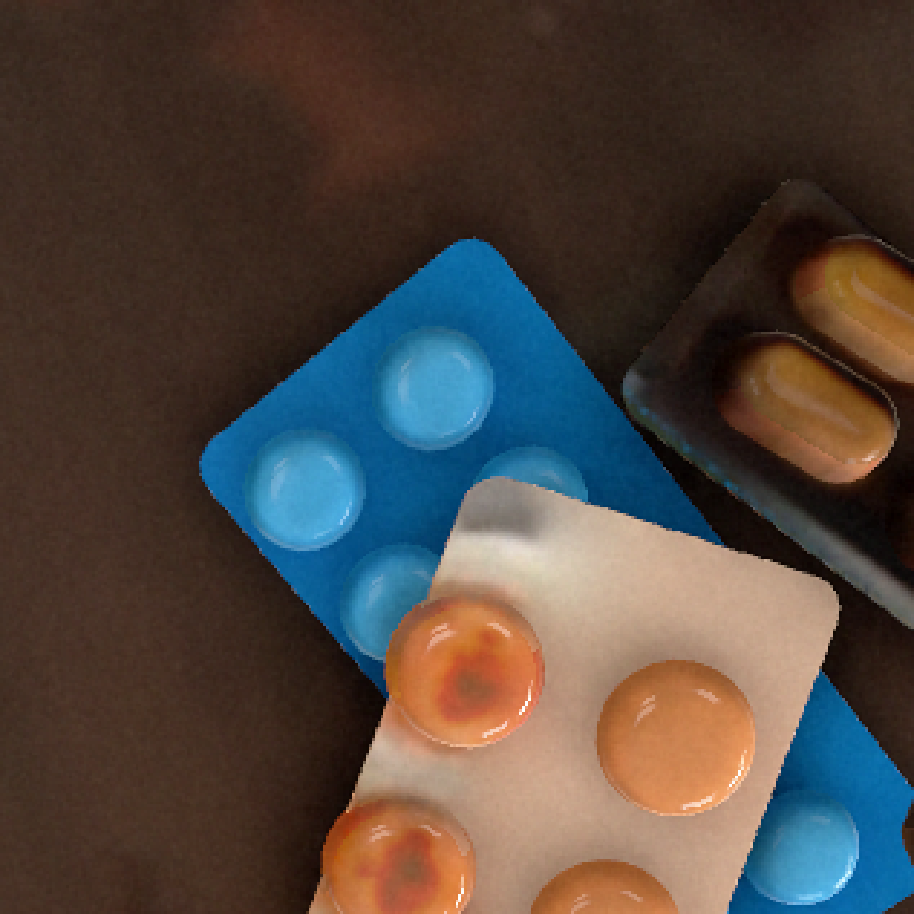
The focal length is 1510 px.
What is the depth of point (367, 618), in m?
0.168
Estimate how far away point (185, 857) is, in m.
0.178
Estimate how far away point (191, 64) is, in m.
0.166
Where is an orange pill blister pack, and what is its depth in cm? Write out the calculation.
Position in the image: (497, 808)
Edges: (356, 784), (725, 907)
Span in pixels = √((725 − 356)² + (907 − 784)²) = 389 px
True span ≈ 4.4 cm
Depth = focal length × true span / span in pixels = 1510 × 4.4 / 389 = 17.1 cm
